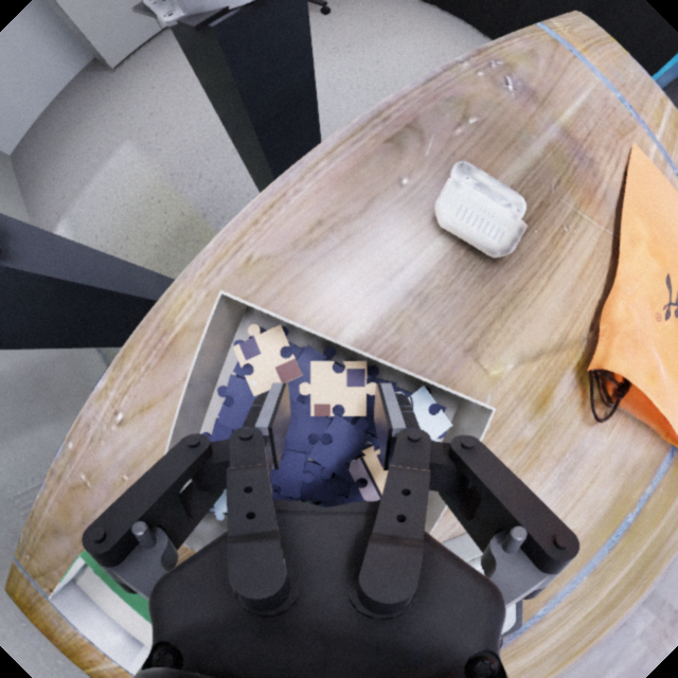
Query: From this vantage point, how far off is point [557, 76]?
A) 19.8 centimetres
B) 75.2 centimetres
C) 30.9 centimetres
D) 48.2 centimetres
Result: A) 19.8 centimetres
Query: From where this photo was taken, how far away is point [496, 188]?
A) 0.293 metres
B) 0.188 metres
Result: B) 0.188 metres
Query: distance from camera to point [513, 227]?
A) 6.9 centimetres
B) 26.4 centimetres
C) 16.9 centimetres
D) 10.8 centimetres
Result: C) 16.9 centimetres
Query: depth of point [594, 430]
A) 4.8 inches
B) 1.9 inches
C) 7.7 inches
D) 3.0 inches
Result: C) 7.7 inches
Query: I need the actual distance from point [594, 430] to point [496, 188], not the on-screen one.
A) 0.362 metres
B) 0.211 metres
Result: B) 0.211 metres
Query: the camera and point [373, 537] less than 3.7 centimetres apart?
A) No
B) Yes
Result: A) No
